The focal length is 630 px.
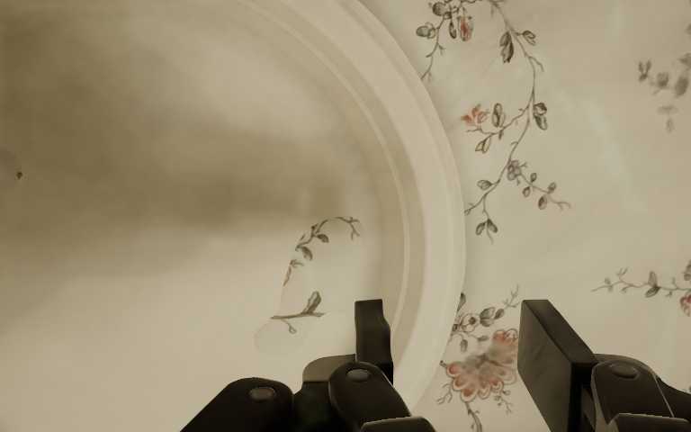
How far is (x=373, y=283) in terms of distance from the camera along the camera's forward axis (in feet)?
0.848

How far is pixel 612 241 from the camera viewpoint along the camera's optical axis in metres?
0.277

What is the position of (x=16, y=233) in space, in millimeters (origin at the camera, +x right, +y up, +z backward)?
(-125, -7, -239)

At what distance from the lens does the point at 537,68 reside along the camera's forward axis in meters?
0.251

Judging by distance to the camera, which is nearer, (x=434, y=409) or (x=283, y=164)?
(x=283, y=164)

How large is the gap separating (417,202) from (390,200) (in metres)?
0.012

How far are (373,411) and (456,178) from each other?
0.140 m

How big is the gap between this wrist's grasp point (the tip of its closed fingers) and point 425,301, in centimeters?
7.6

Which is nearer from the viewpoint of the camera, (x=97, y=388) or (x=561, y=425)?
(x=561, y=425)

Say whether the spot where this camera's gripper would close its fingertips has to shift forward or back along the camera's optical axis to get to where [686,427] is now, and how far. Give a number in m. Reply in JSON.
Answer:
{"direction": "back", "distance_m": 0.072}

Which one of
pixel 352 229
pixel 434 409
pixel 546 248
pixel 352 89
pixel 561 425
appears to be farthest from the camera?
pixel 434 409

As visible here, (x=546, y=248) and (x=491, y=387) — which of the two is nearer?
(x=546, y=248)

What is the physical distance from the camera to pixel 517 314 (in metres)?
0.283

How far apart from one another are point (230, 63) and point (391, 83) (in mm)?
60

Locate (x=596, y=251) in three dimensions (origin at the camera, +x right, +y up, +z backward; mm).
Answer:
(111, -16, -278)

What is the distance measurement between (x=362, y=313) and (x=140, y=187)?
0.122m

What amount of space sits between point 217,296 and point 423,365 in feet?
0.288

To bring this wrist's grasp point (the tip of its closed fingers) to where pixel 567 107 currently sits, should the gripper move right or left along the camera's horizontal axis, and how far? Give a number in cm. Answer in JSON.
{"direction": "right", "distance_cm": 6.3}

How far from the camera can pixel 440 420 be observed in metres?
0.303

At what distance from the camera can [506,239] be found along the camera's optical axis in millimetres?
271

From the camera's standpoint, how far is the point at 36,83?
22.6 centimetres

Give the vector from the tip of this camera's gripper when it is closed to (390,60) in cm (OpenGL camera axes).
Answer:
(-1.2, 8.5, -4.8)

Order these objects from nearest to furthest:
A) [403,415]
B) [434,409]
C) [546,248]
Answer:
[403,415], [546,248], [434,409]

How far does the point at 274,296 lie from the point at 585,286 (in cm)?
14.0

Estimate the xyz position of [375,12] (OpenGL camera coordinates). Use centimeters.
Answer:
(1.2, 7.8, -24.2)

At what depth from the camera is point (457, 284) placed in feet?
0.813

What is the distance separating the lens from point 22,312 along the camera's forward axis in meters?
0.247
